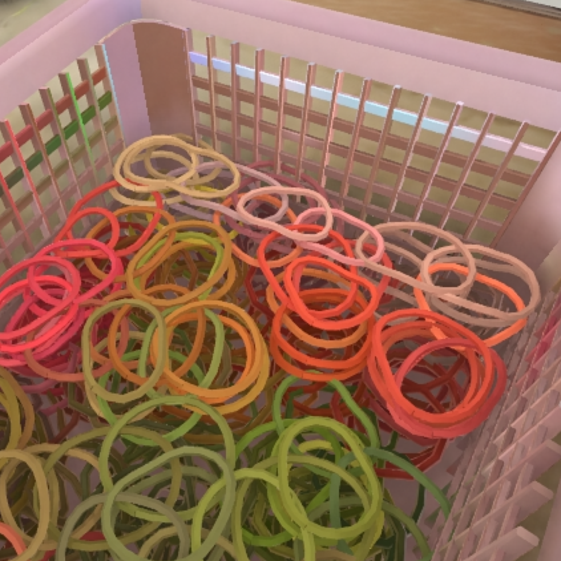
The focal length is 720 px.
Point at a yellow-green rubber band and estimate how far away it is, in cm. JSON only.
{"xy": [313, 422], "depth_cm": 15.3}
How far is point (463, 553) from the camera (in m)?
0.121
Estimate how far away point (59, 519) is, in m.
0.153
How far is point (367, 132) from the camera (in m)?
0.191
